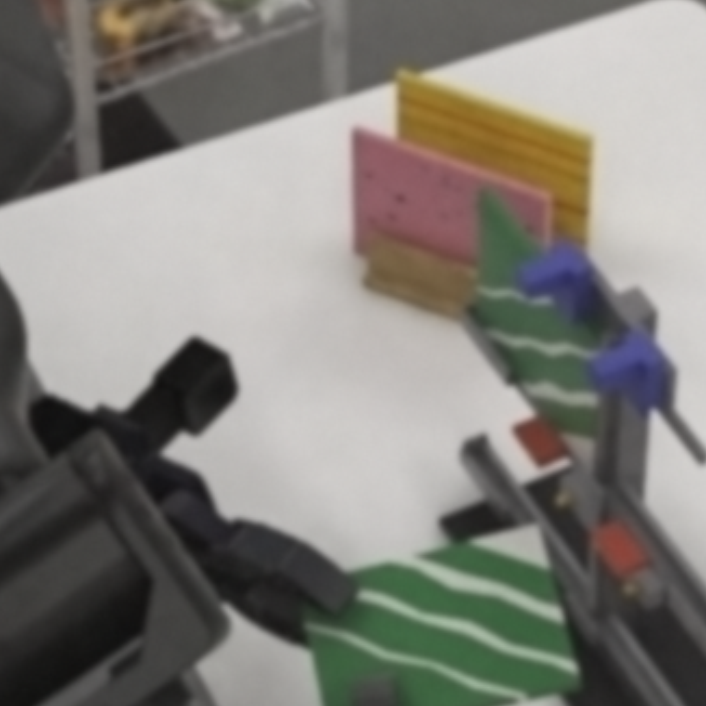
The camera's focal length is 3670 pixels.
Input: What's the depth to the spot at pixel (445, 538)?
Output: Roughly 2.45 metres
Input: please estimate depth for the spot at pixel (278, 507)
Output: Roughly 2.47 metres
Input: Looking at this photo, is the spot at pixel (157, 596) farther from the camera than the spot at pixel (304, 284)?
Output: No
